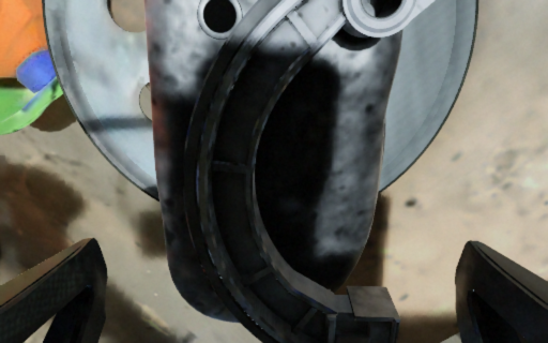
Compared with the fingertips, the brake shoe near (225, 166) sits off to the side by 1.5 centimetres left.
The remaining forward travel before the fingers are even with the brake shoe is 2.3 centimetres.
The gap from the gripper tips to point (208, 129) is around 4.0 centimetres.
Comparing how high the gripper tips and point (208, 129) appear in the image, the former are lower.
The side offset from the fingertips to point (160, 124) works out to 4.0 centimetres left.
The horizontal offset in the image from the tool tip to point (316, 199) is 1.4 centimetres right.
